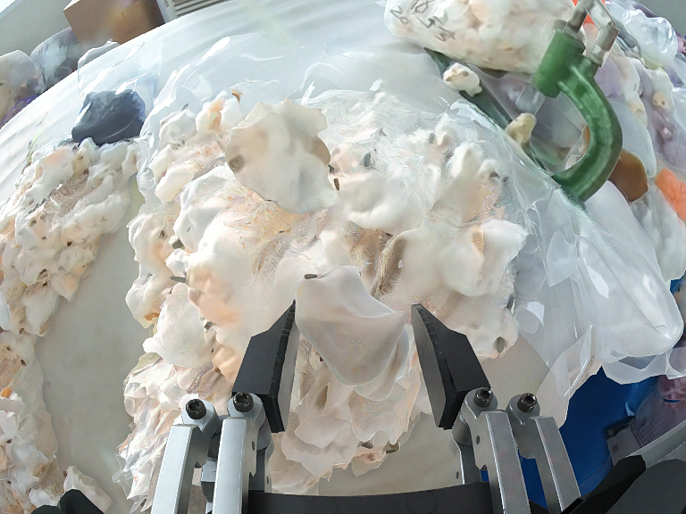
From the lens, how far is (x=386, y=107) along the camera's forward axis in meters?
0.29

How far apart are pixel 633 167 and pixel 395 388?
1.479 feet

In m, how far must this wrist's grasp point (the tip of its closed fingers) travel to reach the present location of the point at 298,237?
0.07

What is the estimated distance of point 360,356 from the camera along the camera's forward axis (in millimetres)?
87

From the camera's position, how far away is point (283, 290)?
16.5cm

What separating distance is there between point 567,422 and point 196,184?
0.76m

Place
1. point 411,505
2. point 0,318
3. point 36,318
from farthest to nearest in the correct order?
point 36,318
point 0,318
point 411,505

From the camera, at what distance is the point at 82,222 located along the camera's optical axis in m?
0.29

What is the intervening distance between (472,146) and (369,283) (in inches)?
6.77

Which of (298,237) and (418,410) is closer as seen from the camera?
(298,237)

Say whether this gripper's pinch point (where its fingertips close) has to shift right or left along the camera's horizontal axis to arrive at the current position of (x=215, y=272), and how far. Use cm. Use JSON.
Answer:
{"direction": "left", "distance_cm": 6.8}

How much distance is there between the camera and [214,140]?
0.30 m

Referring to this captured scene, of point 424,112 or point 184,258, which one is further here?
point 424,112

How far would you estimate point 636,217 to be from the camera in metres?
0.32

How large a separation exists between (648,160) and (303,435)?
2.064 ft

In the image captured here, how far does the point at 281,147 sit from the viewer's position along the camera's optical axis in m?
0.17

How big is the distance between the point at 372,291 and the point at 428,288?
0.177 ft

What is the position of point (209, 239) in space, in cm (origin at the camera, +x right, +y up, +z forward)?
(-6.7, 0.9, 14.8)

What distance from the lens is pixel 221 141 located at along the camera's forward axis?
1.047ft

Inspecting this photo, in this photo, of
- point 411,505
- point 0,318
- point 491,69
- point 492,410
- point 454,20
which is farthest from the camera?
point 491,69

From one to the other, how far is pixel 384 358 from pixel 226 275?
93 mm

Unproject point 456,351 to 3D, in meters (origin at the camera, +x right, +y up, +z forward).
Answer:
(0.038, -0.031, 0.097)

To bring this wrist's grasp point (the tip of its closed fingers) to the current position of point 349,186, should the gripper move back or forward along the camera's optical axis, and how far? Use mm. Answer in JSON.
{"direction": "forward", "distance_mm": 35}

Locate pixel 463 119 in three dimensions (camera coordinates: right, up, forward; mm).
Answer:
(147, 169, 341)

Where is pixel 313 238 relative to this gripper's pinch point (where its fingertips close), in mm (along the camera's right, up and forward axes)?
(-24, 33, 46)

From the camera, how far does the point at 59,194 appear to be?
0.29 metres
